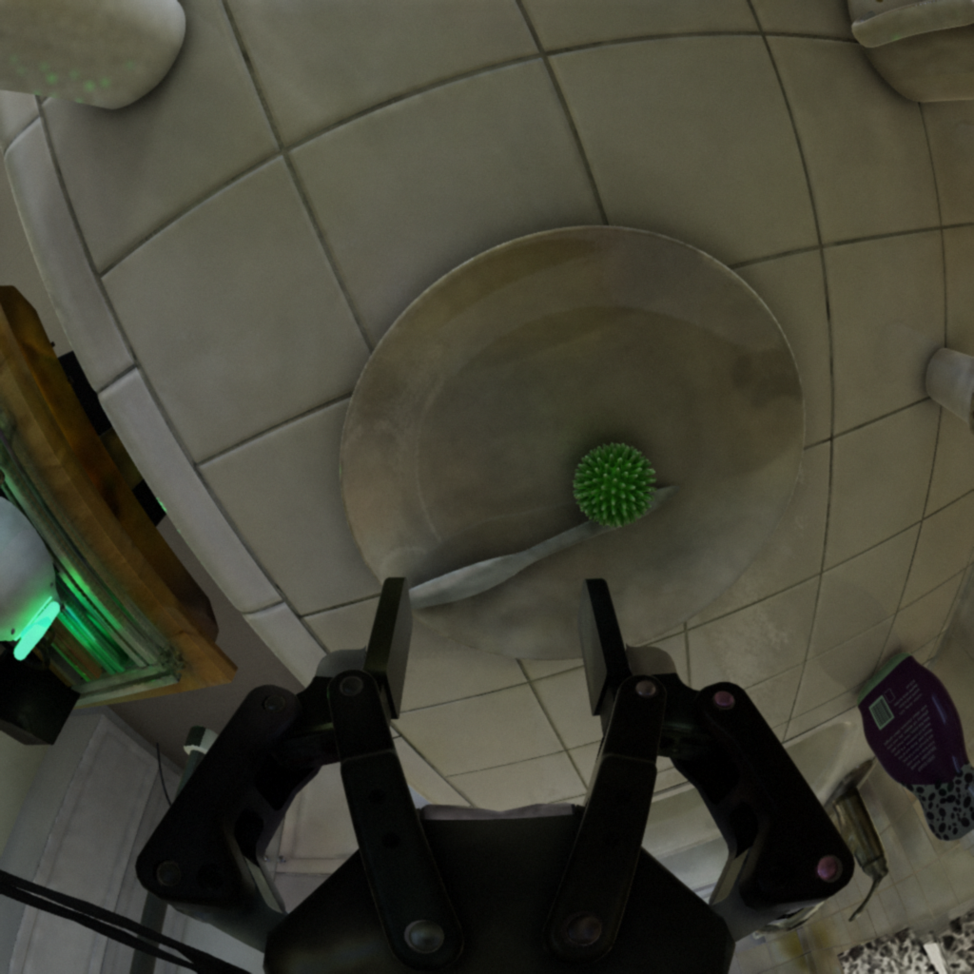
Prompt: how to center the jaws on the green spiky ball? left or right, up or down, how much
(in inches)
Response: right by 2.1, up by 0.3

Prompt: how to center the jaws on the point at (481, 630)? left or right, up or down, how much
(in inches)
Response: left by 0.2, down by 3.4

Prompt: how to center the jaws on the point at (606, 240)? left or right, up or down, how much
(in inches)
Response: right by 1.6, up by 4.0

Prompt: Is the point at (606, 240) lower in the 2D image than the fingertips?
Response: Nope

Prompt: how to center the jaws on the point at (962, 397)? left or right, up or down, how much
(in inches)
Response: right by 10.8, up by 2.3

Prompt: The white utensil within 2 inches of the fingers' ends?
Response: Nope

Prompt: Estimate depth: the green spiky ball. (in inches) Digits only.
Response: 7.7

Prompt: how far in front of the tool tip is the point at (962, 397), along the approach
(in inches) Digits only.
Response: 2.9

